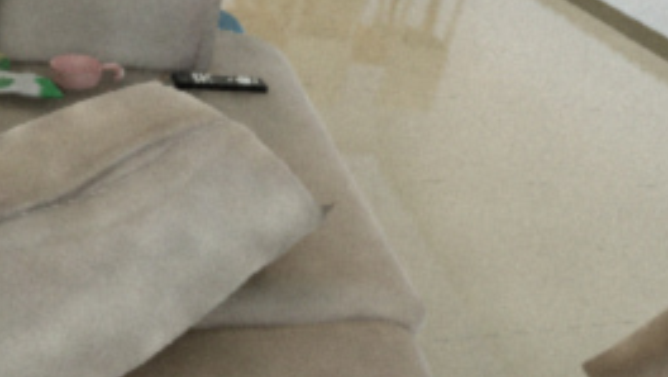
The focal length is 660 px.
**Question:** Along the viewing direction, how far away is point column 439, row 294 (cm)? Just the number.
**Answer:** 146

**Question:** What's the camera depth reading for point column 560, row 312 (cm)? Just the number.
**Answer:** 149

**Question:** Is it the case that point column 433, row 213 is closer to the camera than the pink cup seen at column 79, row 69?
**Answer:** No.

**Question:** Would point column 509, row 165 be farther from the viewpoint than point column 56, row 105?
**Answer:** Yes.

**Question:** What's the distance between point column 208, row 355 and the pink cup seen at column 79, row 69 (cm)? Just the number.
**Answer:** 57

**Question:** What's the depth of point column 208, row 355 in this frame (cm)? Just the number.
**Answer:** 67

